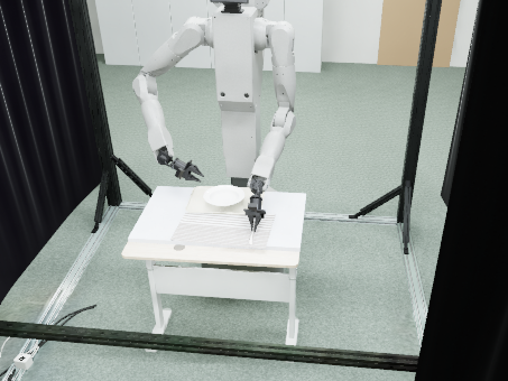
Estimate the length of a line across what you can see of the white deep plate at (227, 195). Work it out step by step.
Physical span ≈ 20.8 cm
Edge pixels: (203, 195), (244, 195)
Span in pixels = 244 − 203 = 41 px
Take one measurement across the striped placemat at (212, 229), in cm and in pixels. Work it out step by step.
Physical span ≈ 44.5 cm
Edge pixels: (176, 229), (270, 230)
Span in pixels = √((270 − 176)² + (230 − 229)²) = 94 px
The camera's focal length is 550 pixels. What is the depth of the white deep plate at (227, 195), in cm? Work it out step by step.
Distance = focal length × physical span ÷ span in pixels = 550 × 20.8 ÷ 41 = 279.0 cm
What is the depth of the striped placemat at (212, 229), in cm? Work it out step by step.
Distance = focal length × physical span ÷ span in pixels = 550 × 44.5 ÷ 94 = 260.4 cm
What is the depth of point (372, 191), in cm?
433.0
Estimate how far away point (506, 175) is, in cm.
128.4
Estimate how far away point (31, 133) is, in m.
3.437
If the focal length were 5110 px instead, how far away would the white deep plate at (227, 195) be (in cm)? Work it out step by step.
Distance = focal length × physical span ÷ span in pixels = 5110 × 20.8 ÷ 41 = 2592.4 cm
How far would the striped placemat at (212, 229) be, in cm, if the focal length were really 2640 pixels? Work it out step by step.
Distance = focal length × physical span ÷ span in pixels = 2640 × 44.5 ÷ 94 = 1249.8 cm
